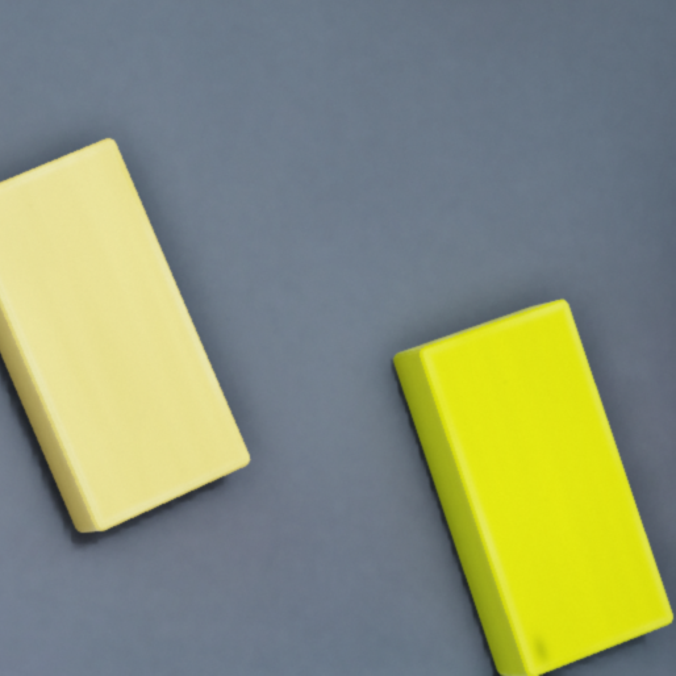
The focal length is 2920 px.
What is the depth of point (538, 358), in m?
0.52
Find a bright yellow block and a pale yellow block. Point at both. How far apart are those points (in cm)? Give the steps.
Bright yellow block: pixel (510, 495), depth ≈ 51.5 cm
Pale yellow block: pixel (100, 367), depth ≈ 49.7 cm
Gap across the image ≈ 7.5 cm
Depth gap = 51.5 − 49.7 = 1.8 cm
Distance = √(gap across the image² + depth gap²) = √(7.5² + 1.8²) = 7.7 cm
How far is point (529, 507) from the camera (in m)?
0.52
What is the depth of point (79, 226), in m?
0.50
